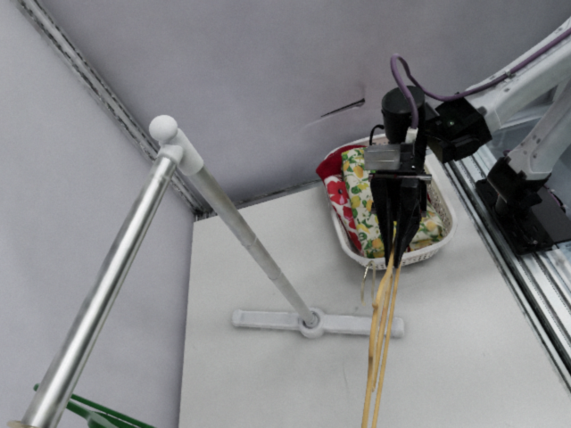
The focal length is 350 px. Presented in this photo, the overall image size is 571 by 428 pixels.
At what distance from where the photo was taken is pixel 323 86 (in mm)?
823

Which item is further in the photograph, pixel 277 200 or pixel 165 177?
pixel 277 200

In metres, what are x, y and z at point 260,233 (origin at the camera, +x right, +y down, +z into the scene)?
(-0.064, 0.051, 0.924)

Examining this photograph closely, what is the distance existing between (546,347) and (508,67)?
491 mm

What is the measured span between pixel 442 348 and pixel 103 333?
609 mm

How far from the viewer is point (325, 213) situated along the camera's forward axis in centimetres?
90.4

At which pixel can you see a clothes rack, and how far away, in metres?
[172,156], 0.314 metres

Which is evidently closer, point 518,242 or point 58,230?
point 58,230

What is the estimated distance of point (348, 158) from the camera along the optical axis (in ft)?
2.590

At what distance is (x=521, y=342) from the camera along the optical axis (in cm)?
61.7

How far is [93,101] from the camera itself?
751mm

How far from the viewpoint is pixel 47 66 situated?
647 mm

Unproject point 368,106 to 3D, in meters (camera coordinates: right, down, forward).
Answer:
(0.208, -0.271, 0.879)

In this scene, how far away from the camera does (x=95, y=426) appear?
0.274 metres

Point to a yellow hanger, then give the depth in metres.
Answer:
(371,384), 0.386 metres

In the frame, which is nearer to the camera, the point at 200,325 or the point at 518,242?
the point at 518,242

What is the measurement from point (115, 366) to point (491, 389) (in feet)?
2.122

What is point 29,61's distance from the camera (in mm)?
609

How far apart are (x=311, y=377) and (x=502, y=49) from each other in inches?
32.90
